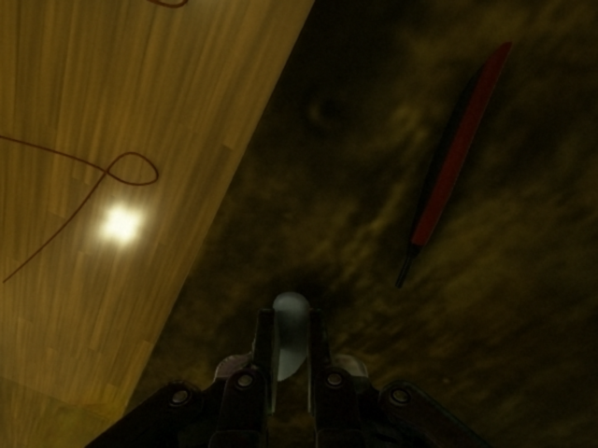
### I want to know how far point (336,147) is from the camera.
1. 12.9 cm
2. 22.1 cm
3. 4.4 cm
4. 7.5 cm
1

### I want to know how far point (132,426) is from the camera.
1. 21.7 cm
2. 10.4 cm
2

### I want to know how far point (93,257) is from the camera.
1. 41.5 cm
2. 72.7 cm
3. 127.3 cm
3

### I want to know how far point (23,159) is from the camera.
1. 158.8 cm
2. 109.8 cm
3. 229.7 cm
2

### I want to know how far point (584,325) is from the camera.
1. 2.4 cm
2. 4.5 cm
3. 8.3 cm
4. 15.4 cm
4

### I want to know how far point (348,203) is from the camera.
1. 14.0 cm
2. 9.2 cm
1

